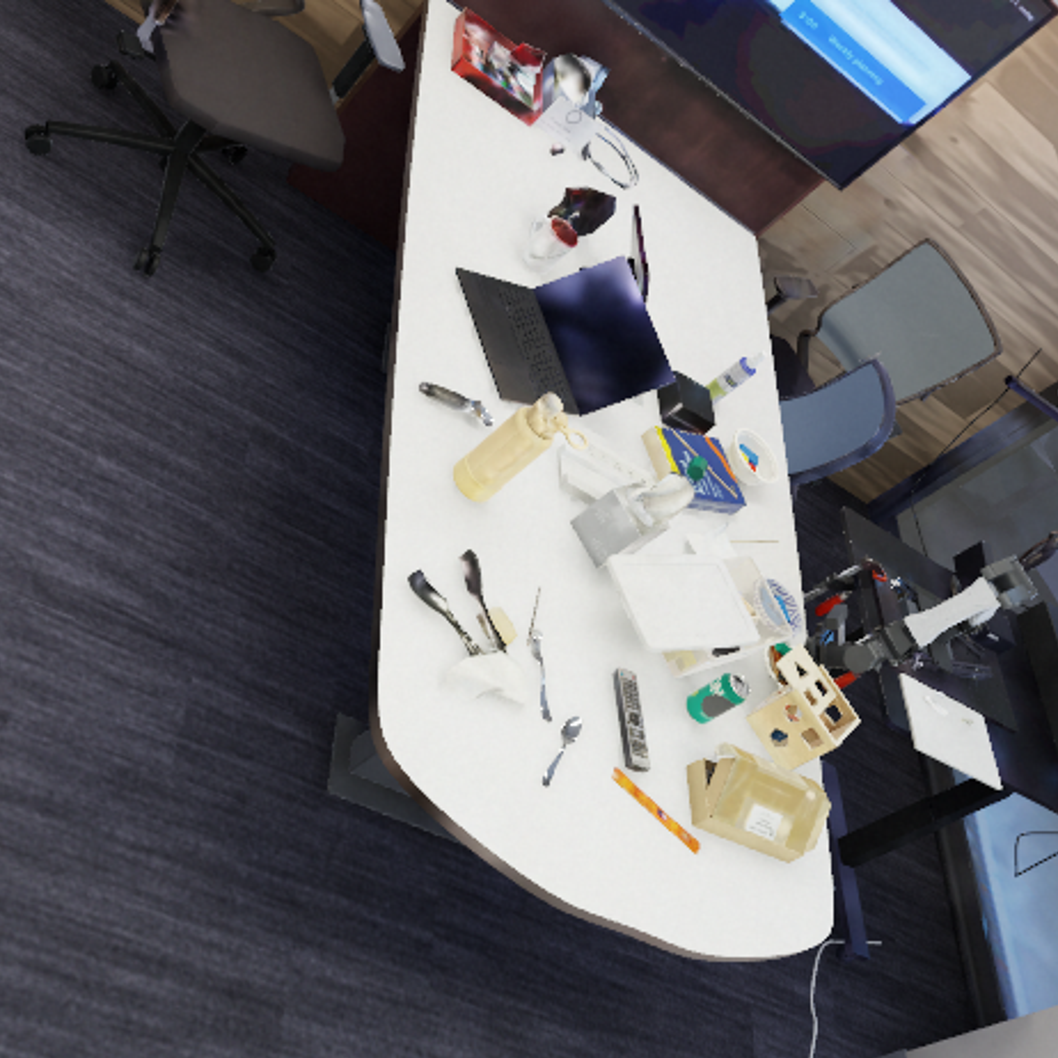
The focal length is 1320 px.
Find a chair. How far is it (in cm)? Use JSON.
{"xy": [220, 65], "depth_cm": 309.1}
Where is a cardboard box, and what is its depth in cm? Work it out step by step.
Pixel: (745, 811)
Opposite edges: (736, 842), (769, 760)
Apparent size = sqrt((769 - 736)^2 + (842 - 760)^2) = 88 px
Actual size ≈ 16.3 cm
Depth = focal length * actual size / apparent size = 1320 * 16.3 / 88 = 244.5 cm
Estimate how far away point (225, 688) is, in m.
2.831
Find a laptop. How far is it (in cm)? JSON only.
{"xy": [578, 328], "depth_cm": 290.6}
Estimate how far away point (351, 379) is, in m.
3.623
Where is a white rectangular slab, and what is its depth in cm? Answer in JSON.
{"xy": [935, 722], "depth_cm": 286.7}
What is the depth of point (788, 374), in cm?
427.6
